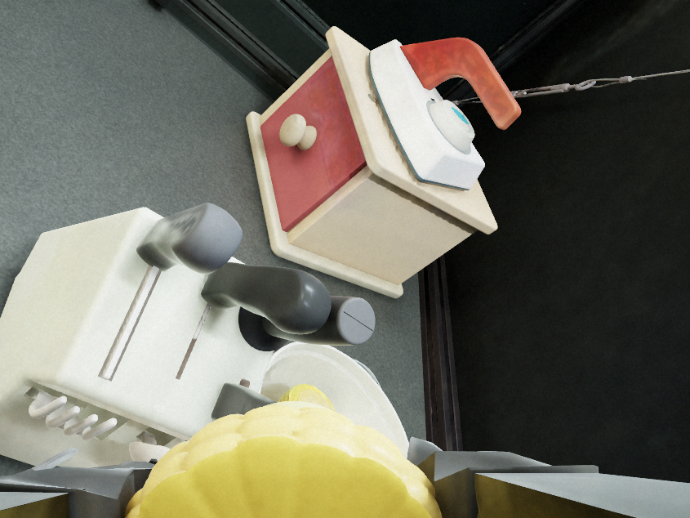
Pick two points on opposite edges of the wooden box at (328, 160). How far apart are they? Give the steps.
Physical span ≈ 18.6 cm
Opposite edges: (277, 98), (420, 269)
Span in pixels = √((420 − 277)² + (269 − 98)²) = 223 px
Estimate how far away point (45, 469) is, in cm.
7.4
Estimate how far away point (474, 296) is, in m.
0.602
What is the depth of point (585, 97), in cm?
64.3
